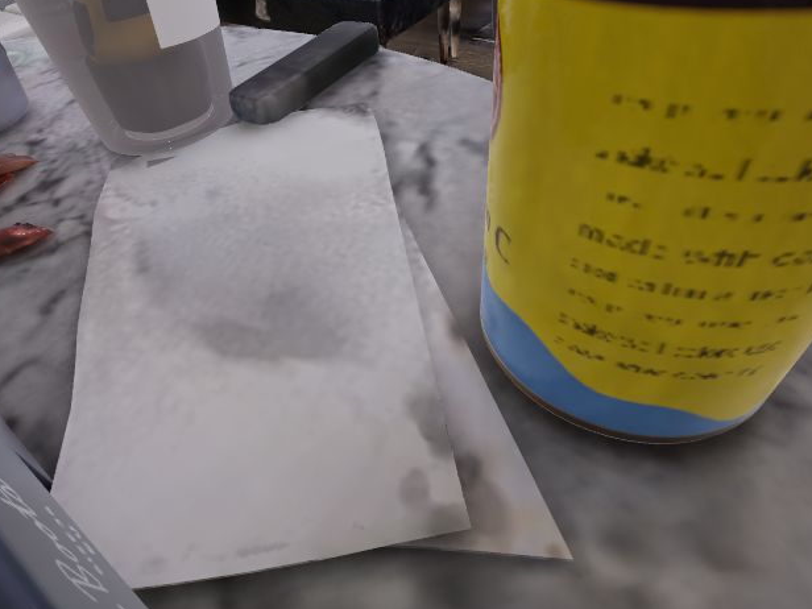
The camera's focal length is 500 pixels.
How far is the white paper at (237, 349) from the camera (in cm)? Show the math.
Actual span ≈ 12.0 cm
Endpoints: (74, 384), (419, 312)
Apparent span = √((419 − 74)² + (384 − 312)²) = 352 px
Distance from the camera = focal length × actual span / apparent span = 500 × 12.0 / 352 = 17.0 cm
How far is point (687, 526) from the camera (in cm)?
12.1
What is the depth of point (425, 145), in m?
0.26
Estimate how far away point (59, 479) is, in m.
0.14
